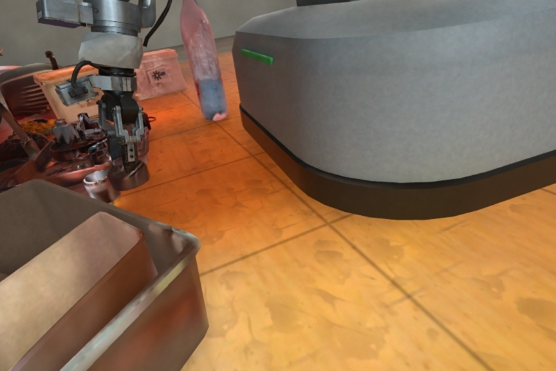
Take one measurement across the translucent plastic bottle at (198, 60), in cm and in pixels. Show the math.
Real span: about 7.9 cm
Edges: (188, 63), (217, 56)
Span in pixels = sqrt((217 - 188)^2 + (63 - 56)^2) = 30 px
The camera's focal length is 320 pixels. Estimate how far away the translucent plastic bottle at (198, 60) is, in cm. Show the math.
Distance from the camera = focal length * real span / span in pixels = 320 * 7.9 / 30 = 84.3 cm
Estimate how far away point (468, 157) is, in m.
0.33
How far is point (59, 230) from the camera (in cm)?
46.2
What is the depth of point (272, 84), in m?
0.45
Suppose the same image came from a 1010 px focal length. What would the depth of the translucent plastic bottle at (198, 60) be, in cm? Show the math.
Distance from the camera = focal length * real span / span in pixels = 1010 * 7.9 / 30 = 266.0 cm
